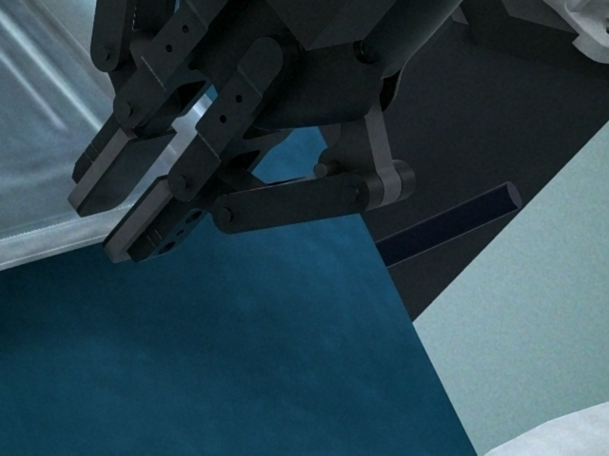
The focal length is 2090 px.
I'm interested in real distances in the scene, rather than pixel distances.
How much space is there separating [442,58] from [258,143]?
37.4 cm

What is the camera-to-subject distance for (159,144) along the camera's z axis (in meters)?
0.665

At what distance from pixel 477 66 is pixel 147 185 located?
324mm

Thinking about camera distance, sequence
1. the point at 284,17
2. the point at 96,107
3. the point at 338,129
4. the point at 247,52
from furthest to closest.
the point at 338,129
the point at 96,107
the point at 247,52
the point at 284,17

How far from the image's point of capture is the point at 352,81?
1.953 feet

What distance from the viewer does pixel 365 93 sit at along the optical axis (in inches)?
23.48

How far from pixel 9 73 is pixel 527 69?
14.40 inches

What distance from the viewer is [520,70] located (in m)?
1.025

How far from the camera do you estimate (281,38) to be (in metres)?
0.601

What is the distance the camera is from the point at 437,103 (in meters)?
1.024

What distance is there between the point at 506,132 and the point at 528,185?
55 mm

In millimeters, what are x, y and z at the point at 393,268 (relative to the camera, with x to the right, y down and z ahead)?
(48, 22, 1130)

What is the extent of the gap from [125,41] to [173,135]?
38mm

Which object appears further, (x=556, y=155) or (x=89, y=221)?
(x=556, y=155)

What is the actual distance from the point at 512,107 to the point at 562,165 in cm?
7.0

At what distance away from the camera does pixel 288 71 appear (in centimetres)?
60.4

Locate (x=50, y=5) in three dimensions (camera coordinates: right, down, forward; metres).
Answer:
(-0.093, -0.082, 0.769)

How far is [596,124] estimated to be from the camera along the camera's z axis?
1.084 meters

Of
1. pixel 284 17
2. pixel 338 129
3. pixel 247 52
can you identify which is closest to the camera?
pixel 284 17

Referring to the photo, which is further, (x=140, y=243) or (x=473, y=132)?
(x=473, y=132)

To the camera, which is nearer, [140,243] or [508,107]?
[140,243]

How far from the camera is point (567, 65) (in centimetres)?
100.8

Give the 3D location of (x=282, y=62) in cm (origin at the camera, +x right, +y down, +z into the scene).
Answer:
(-0.6, -4.7, 59.8)
